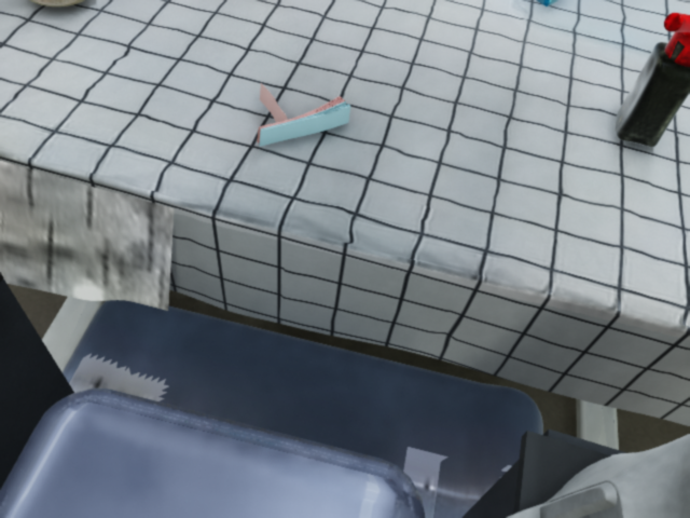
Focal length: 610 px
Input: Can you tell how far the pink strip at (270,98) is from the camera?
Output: around 0.475 metres
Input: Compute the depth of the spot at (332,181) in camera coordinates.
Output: around 0.451 metres
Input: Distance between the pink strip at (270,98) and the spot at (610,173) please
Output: around 0.277 metres
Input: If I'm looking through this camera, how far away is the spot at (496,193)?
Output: around 0.463 metres
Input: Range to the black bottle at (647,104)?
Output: around 0.475 metres
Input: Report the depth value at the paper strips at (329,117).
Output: around 0.472 metres
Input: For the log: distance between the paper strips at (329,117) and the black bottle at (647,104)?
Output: around 0.249 metres
